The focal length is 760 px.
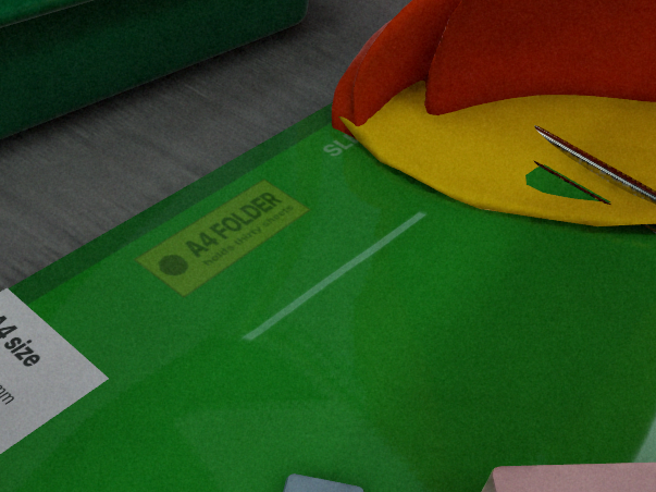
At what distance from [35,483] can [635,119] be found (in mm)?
339

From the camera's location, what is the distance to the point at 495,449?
0.252 meters

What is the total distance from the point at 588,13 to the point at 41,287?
0.274 meters

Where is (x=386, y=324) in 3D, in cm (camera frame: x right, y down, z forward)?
(2.2, 3.0, 28.7)

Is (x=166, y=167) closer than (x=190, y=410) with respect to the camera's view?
No

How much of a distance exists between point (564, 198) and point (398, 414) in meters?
0.152

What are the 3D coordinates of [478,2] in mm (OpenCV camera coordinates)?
(64, -103, 325)

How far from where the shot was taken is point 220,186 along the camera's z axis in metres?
0.334

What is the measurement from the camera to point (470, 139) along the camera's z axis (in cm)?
37.1

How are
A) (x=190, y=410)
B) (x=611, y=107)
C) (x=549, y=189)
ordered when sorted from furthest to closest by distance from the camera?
(x=611, y=107), (x=549, y=189), (x=190, y=410)

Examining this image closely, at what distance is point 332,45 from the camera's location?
1.527 ft

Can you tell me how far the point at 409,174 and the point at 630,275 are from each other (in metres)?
0.107

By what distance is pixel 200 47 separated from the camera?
418mm

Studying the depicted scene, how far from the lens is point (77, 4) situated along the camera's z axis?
13.10 inches

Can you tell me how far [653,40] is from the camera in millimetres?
393

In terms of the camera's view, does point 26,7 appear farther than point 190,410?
Yes

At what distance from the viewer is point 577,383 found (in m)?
0.276

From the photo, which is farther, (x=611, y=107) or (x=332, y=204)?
(x=611, y=107)

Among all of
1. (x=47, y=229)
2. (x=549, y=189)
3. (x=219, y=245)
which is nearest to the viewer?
(x=219, y=245)

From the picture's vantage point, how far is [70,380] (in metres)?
0.256

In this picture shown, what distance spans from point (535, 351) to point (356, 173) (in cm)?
11.8

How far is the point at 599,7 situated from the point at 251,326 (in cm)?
23.0

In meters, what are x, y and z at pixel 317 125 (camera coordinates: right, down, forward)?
(-0.005, -0.058, 0.374)
